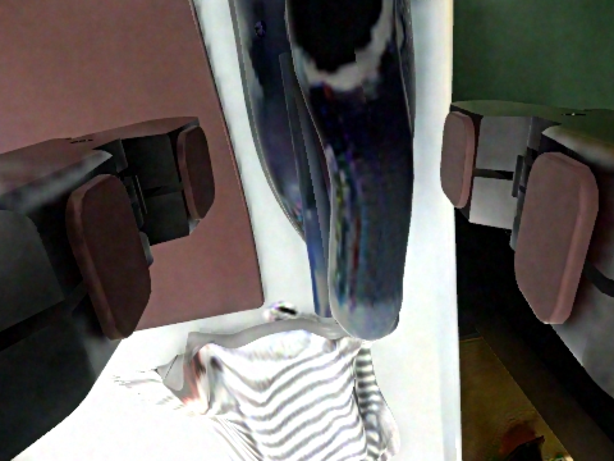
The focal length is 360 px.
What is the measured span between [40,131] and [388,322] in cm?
22.3

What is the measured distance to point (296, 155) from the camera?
0.160 m

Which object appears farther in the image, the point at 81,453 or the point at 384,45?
the point at 81,453

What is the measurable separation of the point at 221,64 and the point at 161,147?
12.8cm

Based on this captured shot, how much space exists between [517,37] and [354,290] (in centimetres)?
109.6

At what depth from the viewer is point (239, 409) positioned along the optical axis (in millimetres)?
276

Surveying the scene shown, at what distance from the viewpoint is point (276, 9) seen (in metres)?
0.171

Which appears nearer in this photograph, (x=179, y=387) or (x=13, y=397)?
(x=13, y=397)

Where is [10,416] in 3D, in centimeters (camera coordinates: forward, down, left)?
(5.4, 2.6, 4.2)

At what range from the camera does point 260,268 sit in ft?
0.888

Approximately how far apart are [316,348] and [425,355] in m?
0.106

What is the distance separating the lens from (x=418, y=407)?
1.126 ft

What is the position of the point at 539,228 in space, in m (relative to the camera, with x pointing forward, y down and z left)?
(0.068, 0.000, -0.044)

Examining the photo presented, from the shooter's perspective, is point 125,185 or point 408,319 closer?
point 125,185

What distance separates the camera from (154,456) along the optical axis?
346 millimetres

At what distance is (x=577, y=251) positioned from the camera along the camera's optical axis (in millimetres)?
56

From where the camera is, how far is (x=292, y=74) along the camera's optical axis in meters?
0.154
